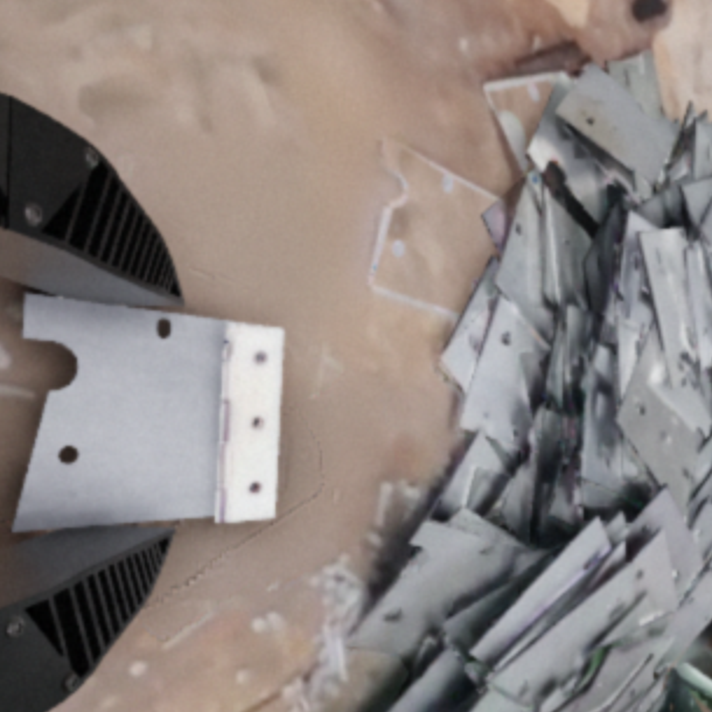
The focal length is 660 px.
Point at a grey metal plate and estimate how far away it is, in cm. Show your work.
Location: (141, 449)
Opposite edges: (113, 525), (125, 305)
Size in the image = √((125 - 113)² + (525 - 305)²) = 220 px
Real size ≈ 5.7 cm
Distance = focal length · real size / size in the image = 660 · 5.7 / 220 = 17.1 cm
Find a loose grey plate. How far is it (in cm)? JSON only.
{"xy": [673, 409], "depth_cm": 28.9}
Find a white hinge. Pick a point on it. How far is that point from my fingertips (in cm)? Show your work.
Where the fingertips would meet: pixel (142, 415), depth ≈ 17.6 cm
White hinge: pixel (260, 461), depth ≈ 19.7 cm
Ahead = object depth - fingertip depth = 19.7 - 17.6 = 2.1 cm
Right of the fingertips ≈ 2.5 cm
Down from the fingertips ≈ 1.4 cm
Distance = √(ahead² + right² + down²) = √(2.1² + 2.5² + 1.4²) = 3.6 cm
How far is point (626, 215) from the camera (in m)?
0.282
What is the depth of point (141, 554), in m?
0.153
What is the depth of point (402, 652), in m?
0.253
